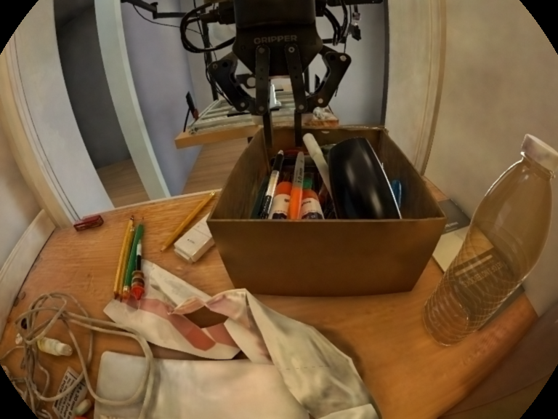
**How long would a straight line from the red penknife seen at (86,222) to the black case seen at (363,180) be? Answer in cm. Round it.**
49

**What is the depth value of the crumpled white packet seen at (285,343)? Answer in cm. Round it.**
14

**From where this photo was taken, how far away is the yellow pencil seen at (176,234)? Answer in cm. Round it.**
30

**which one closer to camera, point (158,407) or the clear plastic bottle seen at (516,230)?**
clear plastic bottle seen at (516,230)

